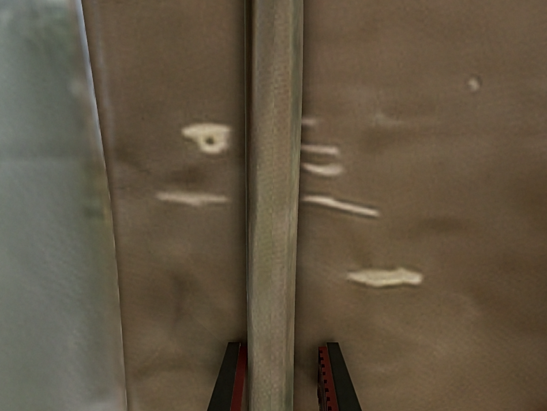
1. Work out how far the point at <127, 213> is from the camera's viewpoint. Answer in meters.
0.154
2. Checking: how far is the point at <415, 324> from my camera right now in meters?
0.164
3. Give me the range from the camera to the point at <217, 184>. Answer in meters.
0.153
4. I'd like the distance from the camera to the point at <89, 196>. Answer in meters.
0.150
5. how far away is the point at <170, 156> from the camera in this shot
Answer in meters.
0.151
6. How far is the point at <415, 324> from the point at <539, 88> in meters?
0.096
